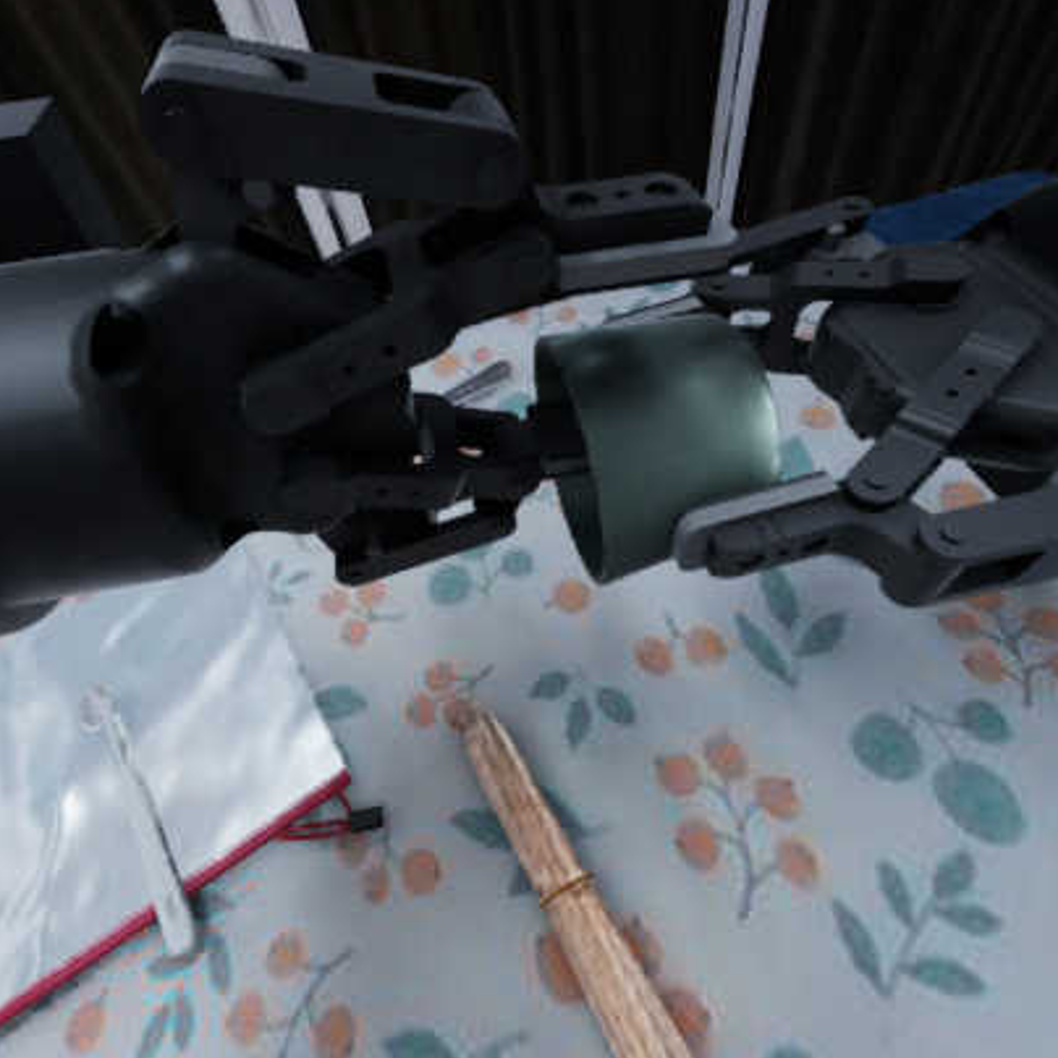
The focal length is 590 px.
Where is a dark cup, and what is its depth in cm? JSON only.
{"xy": [640, 409], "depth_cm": 14.4}
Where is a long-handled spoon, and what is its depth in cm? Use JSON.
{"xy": [90, 713], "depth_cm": 38.2}
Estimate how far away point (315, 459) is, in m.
0.141
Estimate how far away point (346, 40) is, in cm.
54.4
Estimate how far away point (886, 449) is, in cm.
14.4
